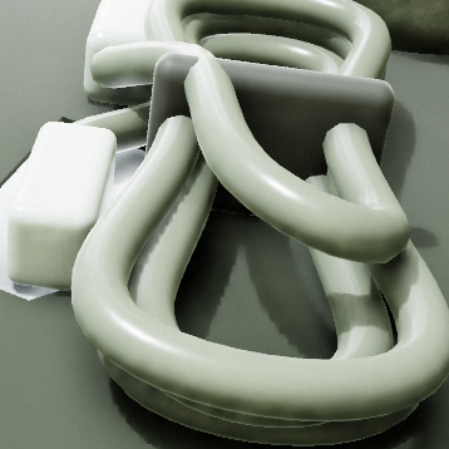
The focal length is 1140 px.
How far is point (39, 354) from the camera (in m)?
0.134
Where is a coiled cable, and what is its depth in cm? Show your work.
Location: (271, 117)
Edge pixels: (6, 268), (387, 182)
Size in the image = √((387 − 6)² + (268 − 182)²) = 391 px
True size ≈ 4.9 cm
Distance from the camera = focal length × true size ÷ size in the image = 1140 × 4.9 ÷ 391 = 14.3 cm
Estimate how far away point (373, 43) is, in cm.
18.0
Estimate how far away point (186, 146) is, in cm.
15.0
